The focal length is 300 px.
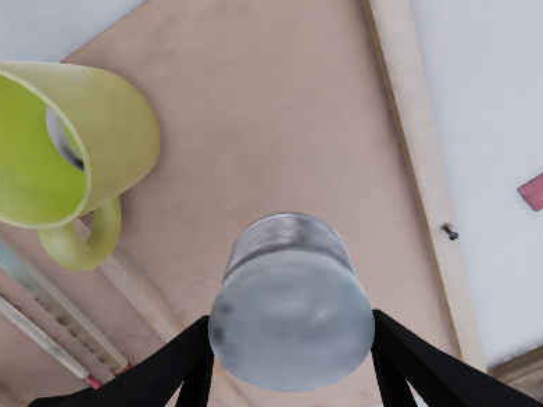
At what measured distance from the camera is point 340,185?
24.8 cm

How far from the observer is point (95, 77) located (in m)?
0.193

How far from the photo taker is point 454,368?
0.197ft

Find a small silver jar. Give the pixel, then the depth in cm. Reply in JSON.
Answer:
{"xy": [324, 239], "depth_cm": 11.9}

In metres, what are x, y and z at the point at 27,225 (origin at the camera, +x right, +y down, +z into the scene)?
(-0.130, 0.014, 0.166)

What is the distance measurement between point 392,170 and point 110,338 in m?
0.333

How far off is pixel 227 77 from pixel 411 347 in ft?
0.682

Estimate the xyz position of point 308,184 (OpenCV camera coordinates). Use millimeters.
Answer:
(32, -12, 248)

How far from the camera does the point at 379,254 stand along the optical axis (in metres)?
0.267

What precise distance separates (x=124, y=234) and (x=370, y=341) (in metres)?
0.240

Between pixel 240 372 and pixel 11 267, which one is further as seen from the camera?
pixel 11 267

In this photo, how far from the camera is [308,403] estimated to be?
1.122 feet

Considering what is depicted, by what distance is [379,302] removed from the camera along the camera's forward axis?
0.284m

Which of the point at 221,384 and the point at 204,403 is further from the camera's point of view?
the point at 221,384

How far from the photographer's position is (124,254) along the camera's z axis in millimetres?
277

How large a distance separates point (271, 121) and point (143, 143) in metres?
0.090

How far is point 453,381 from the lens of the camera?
5.5 cm
